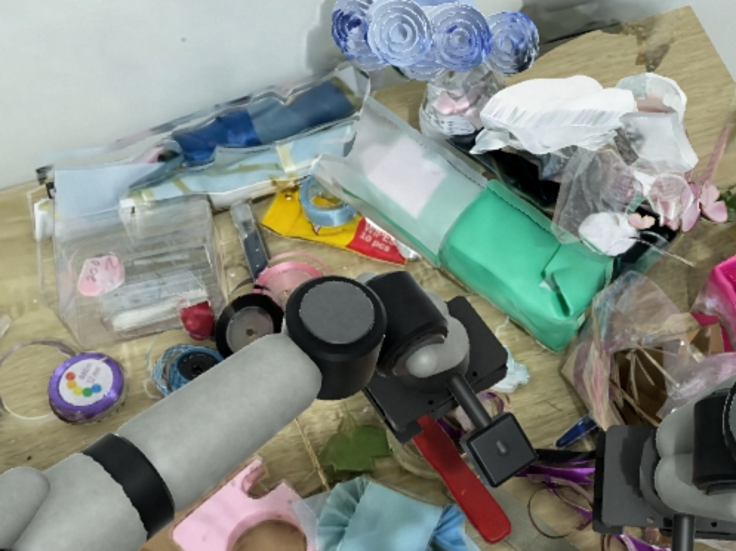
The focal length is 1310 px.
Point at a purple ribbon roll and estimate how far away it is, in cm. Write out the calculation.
Position in the image: (94, 393)
Edge pixels: (48, 401), (128, 374)
Span in the image = sqrt((128 - 48)^2 + (401 - 374)^2) = 84 px
Physical span ≈ 7.4 cm
Depth = focal length * physical span / span in the image = 1310 * 7.4 / 84 = 115.4 cm
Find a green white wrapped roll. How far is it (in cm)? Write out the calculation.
Position in the image: (459, 228)
Edge pixels: (352, 146), (587, 309)
Span in the image = sqrt((587 - 352)^2 + (309 - 146)^2) = 286 px
Physical span ≈ 27.1 cm
Depth = focal length * physical span / span in the image = 1310 * 27.1 / 286 = 124.1 cm
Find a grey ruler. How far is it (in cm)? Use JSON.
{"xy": [522, 538], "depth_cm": 110.7}
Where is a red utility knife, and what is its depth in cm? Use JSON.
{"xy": [487, 511], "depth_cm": 110.3}
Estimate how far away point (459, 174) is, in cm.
120.5
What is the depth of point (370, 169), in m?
1.207
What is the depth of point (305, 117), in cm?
133.2
